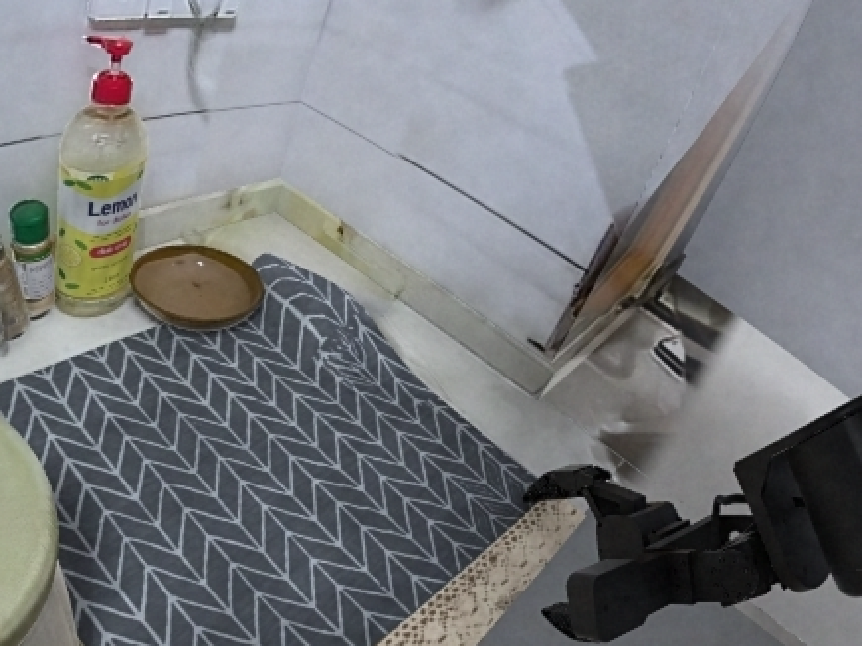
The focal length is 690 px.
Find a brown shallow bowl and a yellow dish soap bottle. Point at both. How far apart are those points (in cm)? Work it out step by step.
Brown shallow bowl: at (171, 286), depth ≈ 71.1 cm
Yellow dish soap bottle: at (86, 169), depth ≈ 53.7 cm
Difference in the image plane ≈ 8.9 cm
Depth difference = 71.1 - 53.7 = 17.4 cm
Straight-line distance = √(difference in the image plane² + depth difference²) = √(8.9² + 17.4²) = 19.5 cm
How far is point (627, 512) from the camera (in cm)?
52.4
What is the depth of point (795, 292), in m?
1.082
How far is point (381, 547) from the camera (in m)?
0.537
